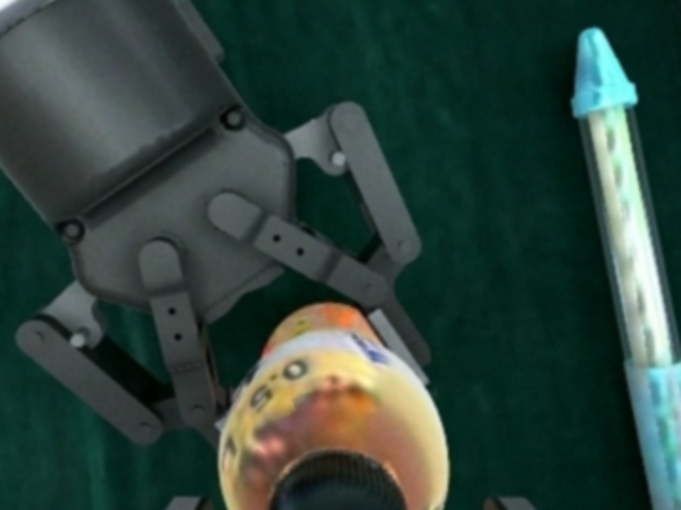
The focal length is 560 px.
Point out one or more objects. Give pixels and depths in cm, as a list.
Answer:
- toy water pump [632,205]: 28.9 cm
- drink bottle [355,402]: 13.9 cm

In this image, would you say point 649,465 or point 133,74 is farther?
point 649,465

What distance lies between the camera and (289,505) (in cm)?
10.7

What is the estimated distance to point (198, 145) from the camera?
0.177 metres

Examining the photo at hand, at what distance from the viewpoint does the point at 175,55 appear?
0.158 m

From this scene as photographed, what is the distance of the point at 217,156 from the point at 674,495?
0.280m

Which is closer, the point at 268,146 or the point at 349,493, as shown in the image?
the point at 349,493

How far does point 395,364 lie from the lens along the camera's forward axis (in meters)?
0.159

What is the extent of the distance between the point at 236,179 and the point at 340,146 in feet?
0.118

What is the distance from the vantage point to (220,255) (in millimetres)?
187

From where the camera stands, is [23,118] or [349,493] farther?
[23,118]

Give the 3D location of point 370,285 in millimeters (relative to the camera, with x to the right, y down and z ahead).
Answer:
(10, 10, 196)

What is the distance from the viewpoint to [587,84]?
294 millimetres

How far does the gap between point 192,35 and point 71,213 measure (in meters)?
0.065

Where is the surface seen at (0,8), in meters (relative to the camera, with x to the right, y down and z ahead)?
(-0.083, -0.060, 0.132)

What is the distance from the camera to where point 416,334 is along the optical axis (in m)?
0.211

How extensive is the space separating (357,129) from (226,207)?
1.97 inches

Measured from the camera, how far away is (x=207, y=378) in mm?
194
